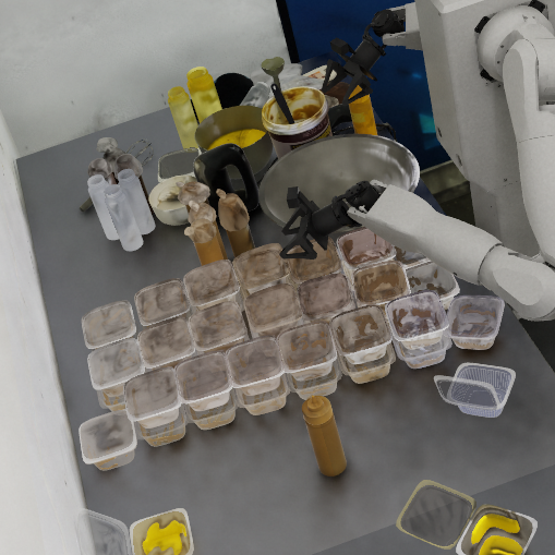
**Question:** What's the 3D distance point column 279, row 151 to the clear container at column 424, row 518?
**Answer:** 1.23 m

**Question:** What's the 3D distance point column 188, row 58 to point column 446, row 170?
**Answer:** 1.04 m

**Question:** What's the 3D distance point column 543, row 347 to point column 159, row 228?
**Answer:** 1.02 m

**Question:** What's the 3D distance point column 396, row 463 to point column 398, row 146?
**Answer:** 0.91 m

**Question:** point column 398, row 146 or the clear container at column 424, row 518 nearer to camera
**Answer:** The clear container at column 424, row 518

